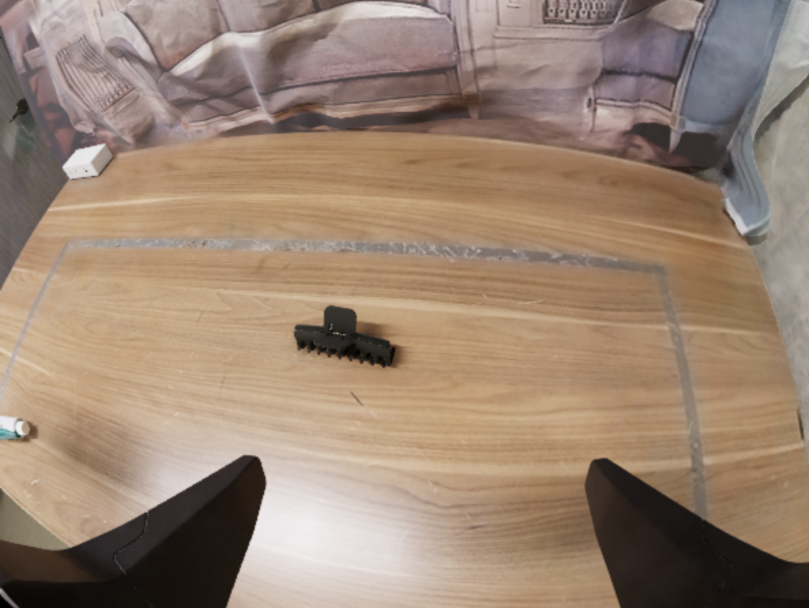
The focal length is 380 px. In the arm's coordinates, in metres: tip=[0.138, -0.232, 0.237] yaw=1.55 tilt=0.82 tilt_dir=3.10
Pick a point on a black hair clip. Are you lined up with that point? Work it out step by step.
Black hair clip: pixel (334, 327)
Going straight down, the gripper lands at: (427, 500)
Error right in the image ≈ -0.093 m
Error up in the image ≈ 0.160 m
Image right, in the arm's axes = (cos(yaw), sin(yaw)) = (cos(1.55), sin(1.55)) = (0.021, 1.000)
Image up, in the arm's axes = (-sin(yaw), cos(yaw)) = (-1.000, 0.021)
Move = error right * image right + error up * image up = -0.093 * (0.021, 1.000) + 0.160 * (-1.000, 0.021) = (-0.162, -0.090) m
Goal = tip + move = (0.138, -0.232) + (-0.162, -0.090) = (-0.024, -0.322) m
Distance to move = sqrt((-0.162)^2 + (-0.090)^2) = 0.185 m
Lined up (within 0.02 m)? 0.185 >= 0.02, so no
